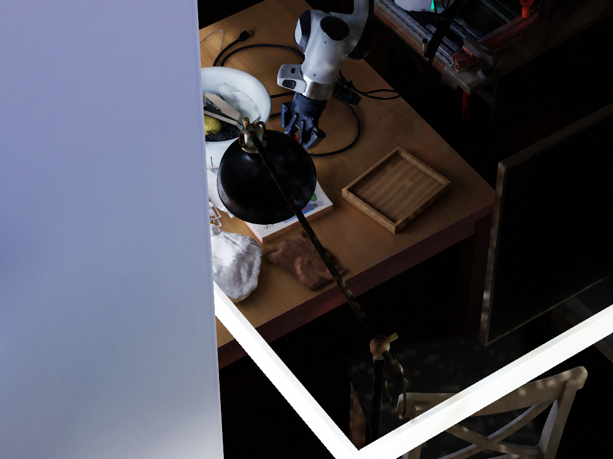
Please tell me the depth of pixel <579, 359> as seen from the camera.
About 5.10 meters.
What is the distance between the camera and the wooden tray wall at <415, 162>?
About 4.53 meters.
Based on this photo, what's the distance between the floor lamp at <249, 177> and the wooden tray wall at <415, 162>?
About 0.85 meters.
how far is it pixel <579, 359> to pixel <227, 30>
About 1.31 meters.
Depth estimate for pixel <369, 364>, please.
About 4.47 meters.
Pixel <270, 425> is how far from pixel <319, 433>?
About 1.50 meters.
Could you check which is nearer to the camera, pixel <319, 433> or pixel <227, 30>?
Pixel <319, 433>.
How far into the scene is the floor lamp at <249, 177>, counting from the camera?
About 3.77 meters.
